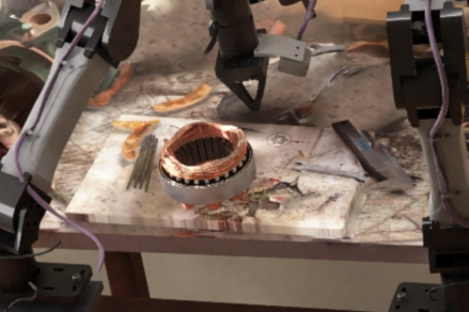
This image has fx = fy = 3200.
the grey stator seen at [229, 171] measured width: 0.13 m
sensor-to-grey stator seen at [229, 171] distance: 4.33 m
